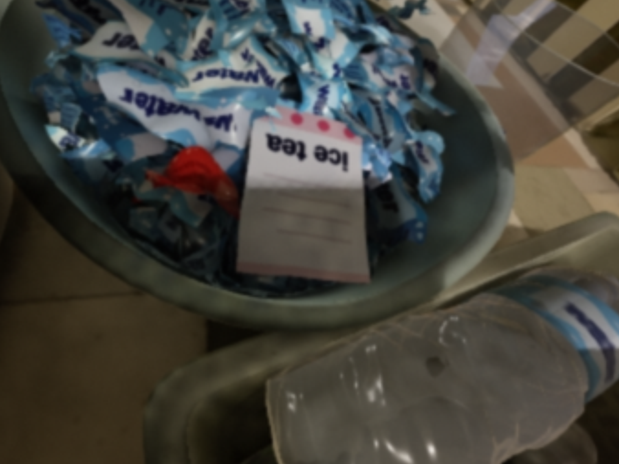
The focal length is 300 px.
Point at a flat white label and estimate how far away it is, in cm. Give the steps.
Pixel: (303, 182)
Edge pixels: (245, 187), (364, 198)
Span in pixels = √((364 - 245)² + (198 - 187)²) = 120 px
Actual span ≈ 7.9 cm
Depth = focal length × actual span / span in pixels = 300 × 7.9 / 120 = 19.8 cm
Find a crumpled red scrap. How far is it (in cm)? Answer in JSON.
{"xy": [182, 173], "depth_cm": 18.4}
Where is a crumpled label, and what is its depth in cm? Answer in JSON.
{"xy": [336, 101], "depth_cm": 23.5}
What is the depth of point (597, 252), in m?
0.302
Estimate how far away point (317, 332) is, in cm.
16.0
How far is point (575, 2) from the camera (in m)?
1.357
